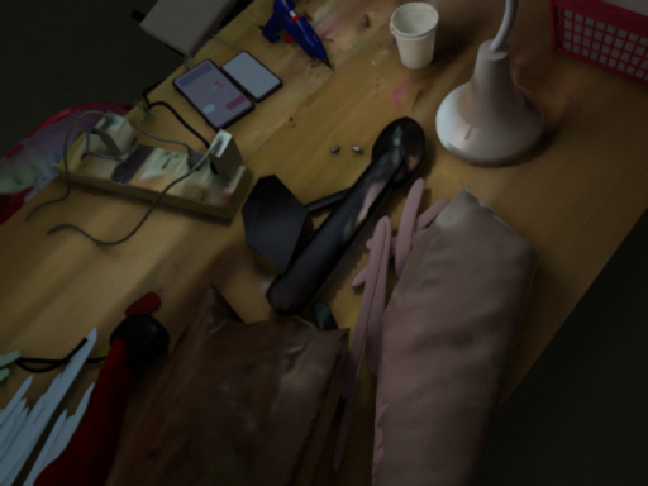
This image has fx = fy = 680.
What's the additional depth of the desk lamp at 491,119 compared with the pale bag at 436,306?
14.4 centimetres

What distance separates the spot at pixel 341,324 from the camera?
88.3 centimetres

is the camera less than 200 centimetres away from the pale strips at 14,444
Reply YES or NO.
YES

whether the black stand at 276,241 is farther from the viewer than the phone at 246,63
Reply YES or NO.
NO

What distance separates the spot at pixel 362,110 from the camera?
106.2 centimetres

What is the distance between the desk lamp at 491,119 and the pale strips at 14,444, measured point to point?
75.5 centimetres

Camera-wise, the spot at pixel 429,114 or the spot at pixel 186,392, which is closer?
the spot at pixel 186,392

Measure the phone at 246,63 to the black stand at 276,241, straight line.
38.3 centimetres

